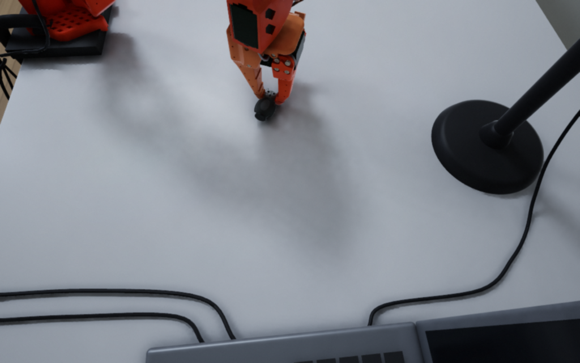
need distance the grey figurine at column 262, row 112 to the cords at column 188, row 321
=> Straight line: 21.9 cm.
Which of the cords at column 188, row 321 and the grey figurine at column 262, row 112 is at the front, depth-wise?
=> The cords is nearer the lens.
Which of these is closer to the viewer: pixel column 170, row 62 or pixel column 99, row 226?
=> Should be pixel column 99, row 226.
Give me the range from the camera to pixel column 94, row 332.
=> Its depth is about 27.2 cm.
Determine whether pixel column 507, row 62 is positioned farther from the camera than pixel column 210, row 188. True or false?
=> True
